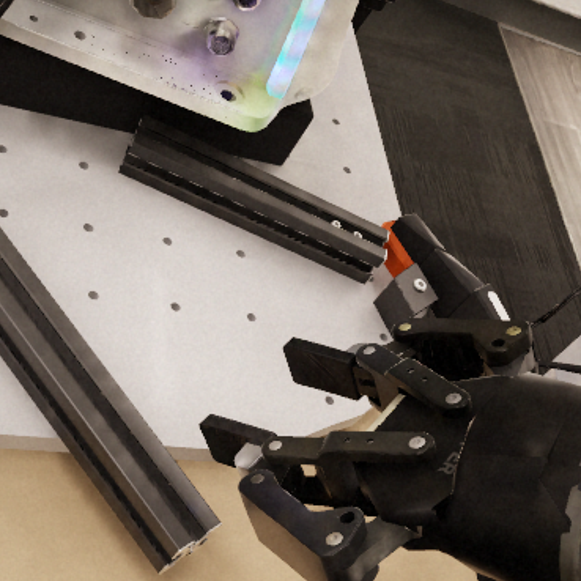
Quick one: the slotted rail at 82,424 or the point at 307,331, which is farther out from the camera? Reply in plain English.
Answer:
Between the point at 307,331 and the slotted rail at 82,424, the one lying at greater depth is the point at 307,331.
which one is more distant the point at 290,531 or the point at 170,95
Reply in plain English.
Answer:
In this photo, of the point at 290,531 and the point at 170,95, the more distant one is the point at 170,95.
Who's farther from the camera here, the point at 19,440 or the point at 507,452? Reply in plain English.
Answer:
Of the point at 19,440 and the point at 507,452, the one farther from the camera is the point at 19,440.
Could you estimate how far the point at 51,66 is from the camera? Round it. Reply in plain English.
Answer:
In this image, the depth of the point at 51,66 is roughly 56cm.
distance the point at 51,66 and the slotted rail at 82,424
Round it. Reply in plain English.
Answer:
The estimated distance from the slotted rail at 82,424 to the point at 51,66 is 20cm.
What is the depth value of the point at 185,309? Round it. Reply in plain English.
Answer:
The point at 185,309 sits 55cm from the camera.
